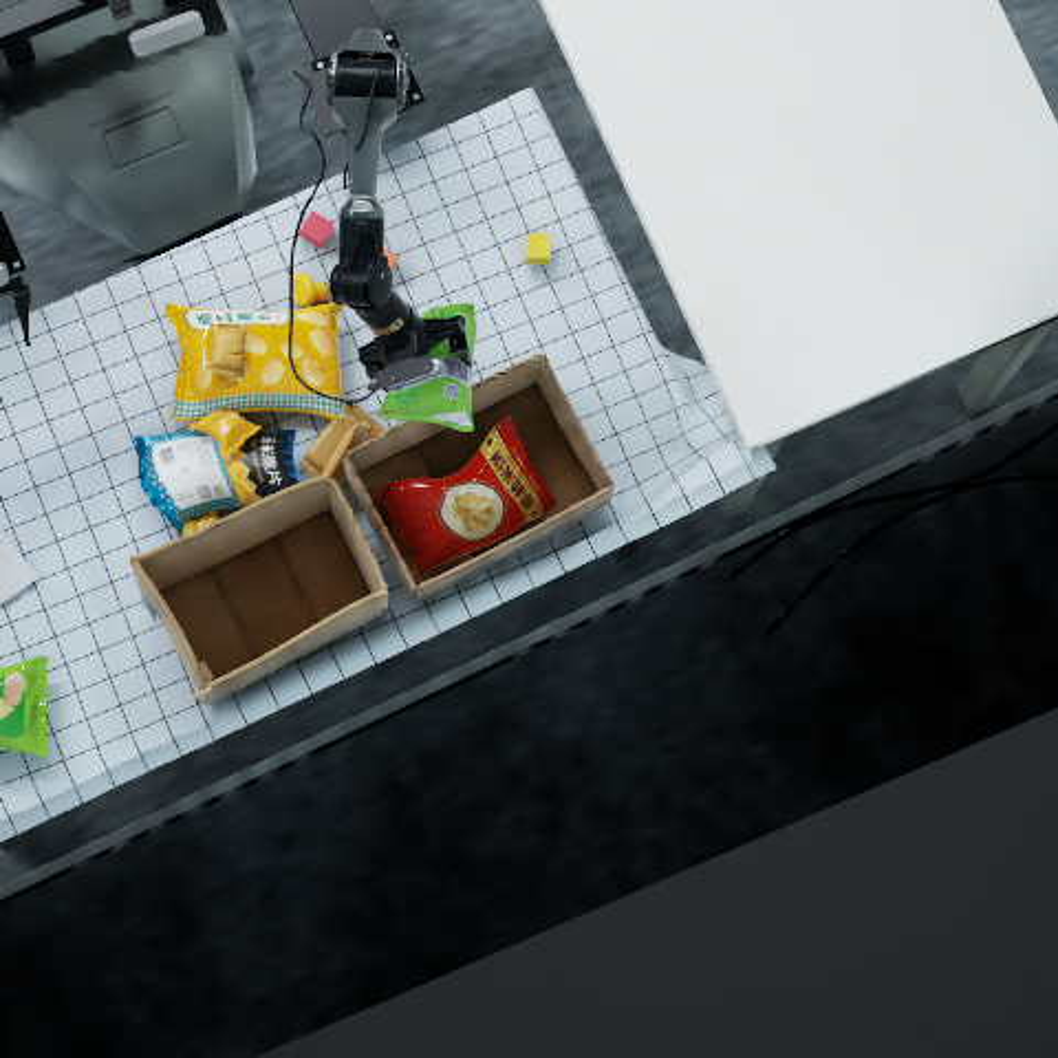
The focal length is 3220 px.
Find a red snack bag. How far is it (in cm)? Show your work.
Position in the image: (468, 503)
Opposite edges: (399, 533), (530, 463)
Size in pixels = √((530 − 399)² + (533 − 463)²) = 149 px
Real size ≈ 20.4 cm
Distance from the camera = focal length × real size ÷ size in pixels = 3220 × 20.4 ÷ 149 = 440.9 cm
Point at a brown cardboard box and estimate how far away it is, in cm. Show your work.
Position in the image: (311, 569)
Opposite edges: (166, 632), (363, 533)
Size in pixels = √((363 − 166)² + (632 − 533)²) = 220 px
Real size ≈ 28.8 cm
Distance from the camera = focal length × real size ÷ size in pixels = 3220 × 28.8 ÷ 220 = 421.5 cm
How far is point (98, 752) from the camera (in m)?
4.355
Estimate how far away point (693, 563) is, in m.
5.172
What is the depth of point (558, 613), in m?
5.209
